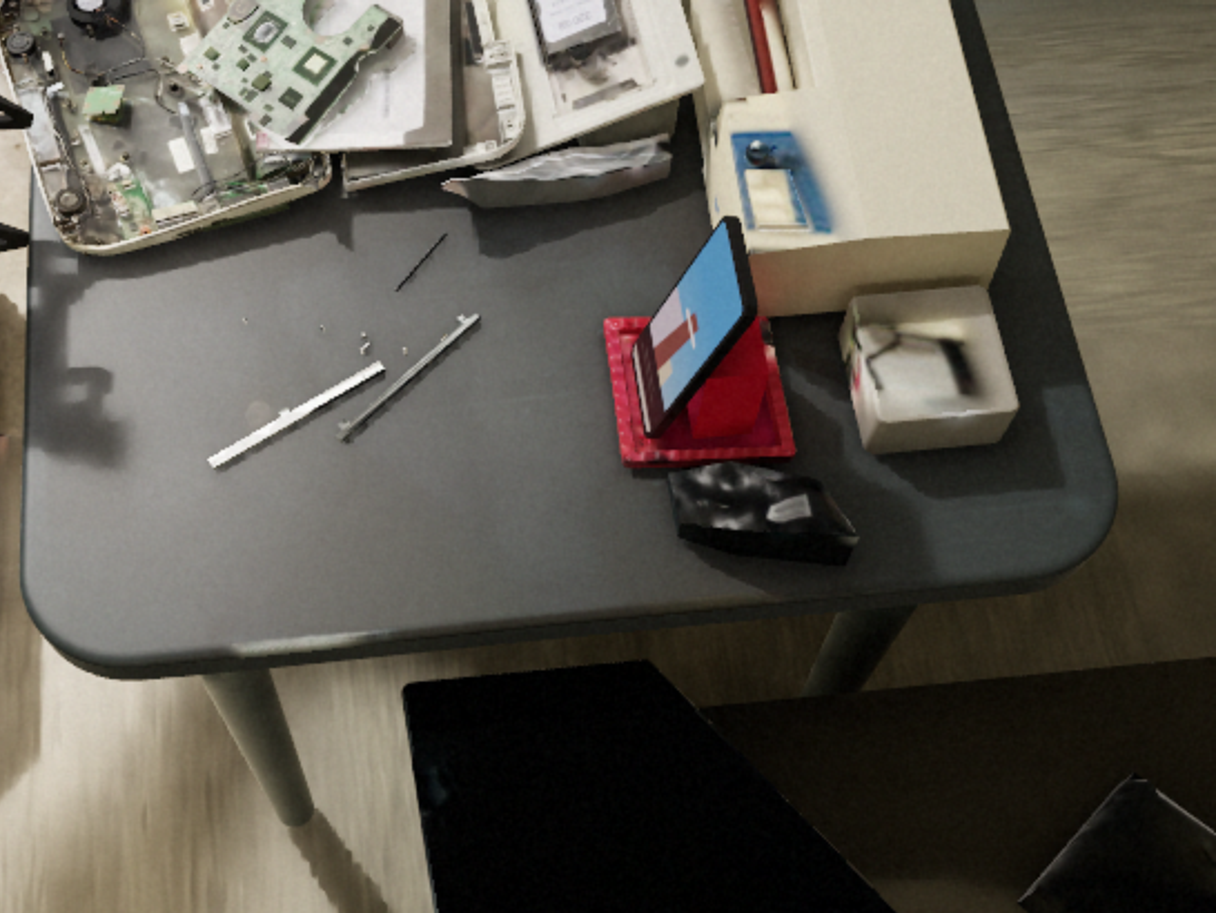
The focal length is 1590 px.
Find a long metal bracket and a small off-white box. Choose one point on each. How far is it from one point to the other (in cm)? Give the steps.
Long metal bracket: at (437, 350), depth: about 115.3 cm
Small off-white box: at (918, 370), depth: about 109.6 cm
Offset in the image plane: about 33.5 cm
Depth offset = 115.3 - 109.6 = 5.7 cm
Total distance = sqrt(offset in the image plane^2 + depth offset^2) = sqrt(33.5^2 + 5.7^2) = 34.0 cm
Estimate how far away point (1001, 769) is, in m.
1.204
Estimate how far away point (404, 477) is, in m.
1.112
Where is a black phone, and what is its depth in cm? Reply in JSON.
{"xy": [722, 283], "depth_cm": 101.2}
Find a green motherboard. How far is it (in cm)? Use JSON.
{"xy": [295, 63], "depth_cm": 121.8}
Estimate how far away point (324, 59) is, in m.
1.215
